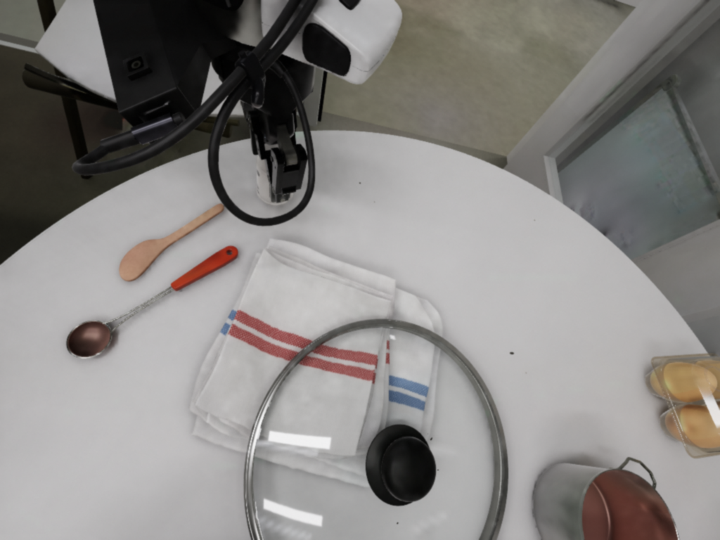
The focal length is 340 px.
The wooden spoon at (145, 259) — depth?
Around 35.0cm.
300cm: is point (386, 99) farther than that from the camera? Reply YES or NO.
NO.
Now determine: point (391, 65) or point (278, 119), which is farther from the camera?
Point (391, 65).
